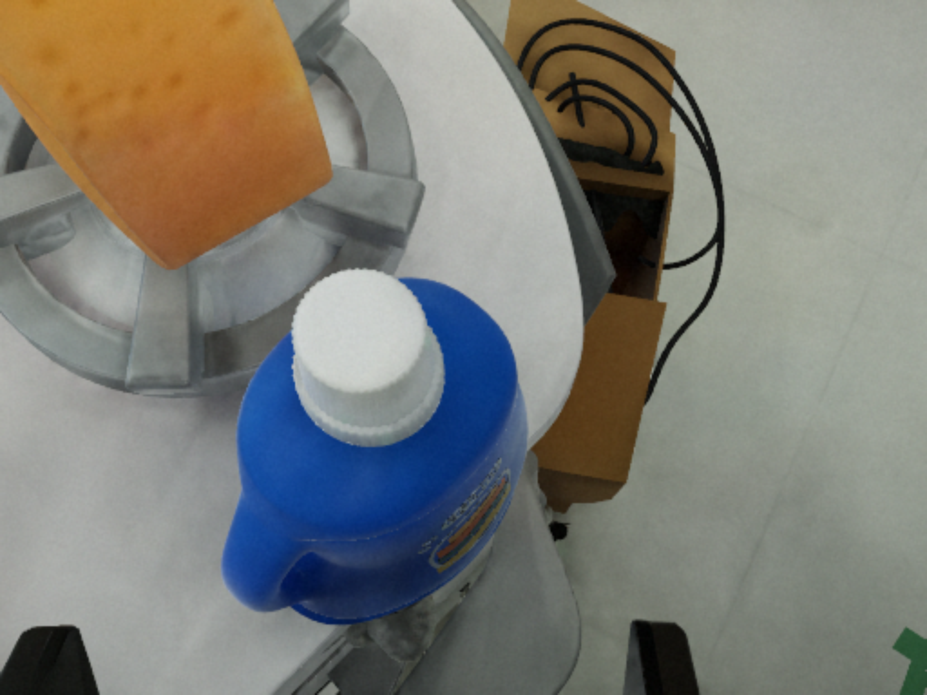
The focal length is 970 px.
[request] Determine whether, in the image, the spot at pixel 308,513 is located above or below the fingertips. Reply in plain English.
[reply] In the image, the spot at pixel 308,513 is above the fingertips.
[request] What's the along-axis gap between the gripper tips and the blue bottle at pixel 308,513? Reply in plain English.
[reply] In the pointing direction, the distance still to close between the jaws and the blue bottle at pixel 308,513 is 2.6 centimeters.
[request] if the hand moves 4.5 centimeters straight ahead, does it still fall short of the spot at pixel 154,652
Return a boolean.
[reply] true
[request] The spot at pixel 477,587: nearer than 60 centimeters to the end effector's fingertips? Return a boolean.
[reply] true
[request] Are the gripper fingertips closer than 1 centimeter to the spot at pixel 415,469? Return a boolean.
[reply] false
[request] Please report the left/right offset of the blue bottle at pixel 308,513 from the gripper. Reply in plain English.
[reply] Measured left/right from the fingertips, the blue bottle at pixel 308,513 sits 1.2 centimeters left.
